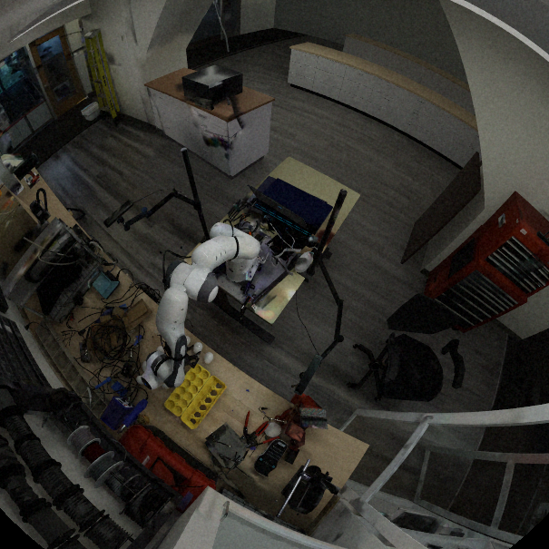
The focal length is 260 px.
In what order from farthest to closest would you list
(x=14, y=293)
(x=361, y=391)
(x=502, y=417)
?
1. (x=361, y=391)
2. (x=14, y=293)
3. (x=502, y=417)

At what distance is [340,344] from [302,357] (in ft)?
1.231

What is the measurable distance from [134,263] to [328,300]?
6.634 ft

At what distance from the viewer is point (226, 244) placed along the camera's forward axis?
3.365 ft

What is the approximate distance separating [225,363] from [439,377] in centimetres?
165.4

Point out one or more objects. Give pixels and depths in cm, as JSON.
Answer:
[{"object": "black handheld gadget", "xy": [275, 446], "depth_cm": 106.9}, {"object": "red bench vise", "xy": [292, 423], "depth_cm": 105.6}, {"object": "blue soldering station", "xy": [114, 419], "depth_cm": 96.0}, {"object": "yellow egg tray", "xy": [195, 377], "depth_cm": 121.4}]

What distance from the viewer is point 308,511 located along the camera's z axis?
29.31 inches

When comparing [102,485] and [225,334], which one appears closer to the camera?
[102,485]

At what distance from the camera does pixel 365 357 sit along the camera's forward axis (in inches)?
88.23

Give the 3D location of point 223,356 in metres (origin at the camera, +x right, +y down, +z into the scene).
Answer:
(-0.442, 0.719, 2.174)

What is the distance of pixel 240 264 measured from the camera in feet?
4.265

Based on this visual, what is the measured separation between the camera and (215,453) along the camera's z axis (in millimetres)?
1048

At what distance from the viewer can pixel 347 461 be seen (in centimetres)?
108.0

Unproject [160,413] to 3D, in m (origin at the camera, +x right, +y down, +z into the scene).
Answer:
(-0.584, 0.727, 1.126)

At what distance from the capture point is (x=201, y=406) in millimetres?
1167

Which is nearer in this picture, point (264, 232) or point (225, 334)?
point (264, 232)

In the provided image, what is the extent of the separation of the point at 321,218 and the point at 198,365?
1.126 meters

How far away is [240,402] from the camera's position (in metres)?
1.196
